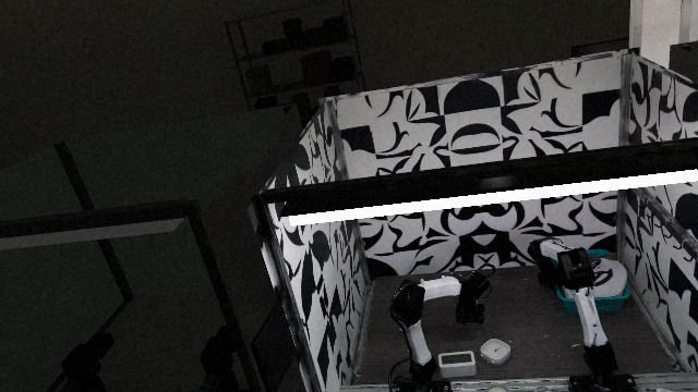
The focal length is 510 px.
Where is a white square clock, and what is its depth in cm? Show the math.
Pixel: (495, 353)
Opposite edges: (486, 342), (505, 361)
Span in pixels = √((505 − 486)² + (361 − 342)²) = 27 px
Actual span ≈ 9.7 cm
Depth = focal length × actual span ÷ span in pixels = 510 × 9.7 ÷ 27 = 183.2 cm
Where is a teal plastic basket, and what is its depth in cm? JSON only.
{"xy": [620, 298], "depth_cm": 195.7}
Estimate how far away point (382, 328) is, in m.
2.227
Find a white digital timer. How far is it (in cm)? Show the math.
Pixel: (467, 362)
Opposite edges: (439, 366), (475, 362)
Span in pixels = √((475 − 439)² + (366 − 362)²) = 36 px
Actual span ≈ 13.0 cm
Depth = focal length × actual span ÷ span in pixels = 510 × 13.0 ÷ 36 = 184.2 cm
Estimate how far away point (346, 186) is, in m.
1.250
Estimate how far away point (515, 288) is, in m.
2.302
